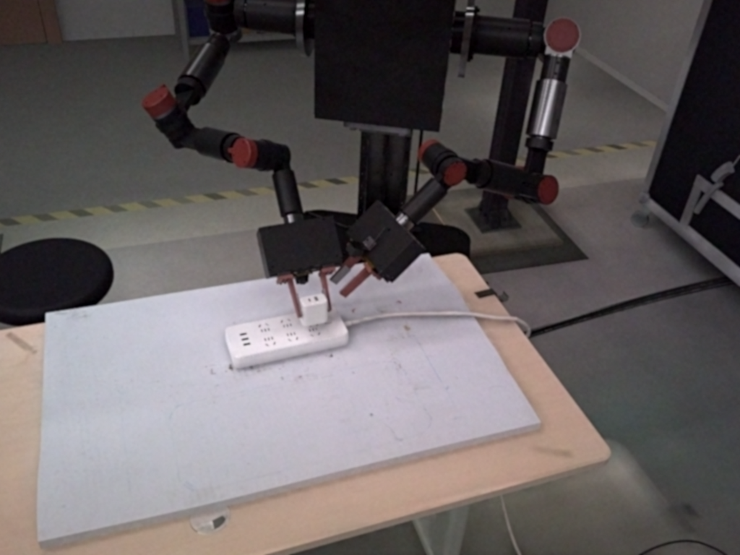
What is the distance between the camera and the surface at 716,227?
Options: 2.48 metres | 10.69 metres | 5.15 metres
2.48 metres

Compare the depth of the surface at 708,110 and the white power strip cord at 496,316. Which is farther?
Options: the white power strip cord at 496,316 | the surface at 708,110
the surface at 708,110

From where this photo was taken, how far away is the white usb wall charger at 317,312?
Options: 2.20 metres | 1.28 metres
1.28 metres

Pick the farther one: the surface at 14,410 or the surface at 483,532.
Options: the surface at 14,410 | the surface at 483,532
the surface at 483,532

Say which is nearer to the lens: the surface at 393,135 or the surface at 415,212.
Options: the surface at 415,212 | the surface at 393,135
the surface at 415,212

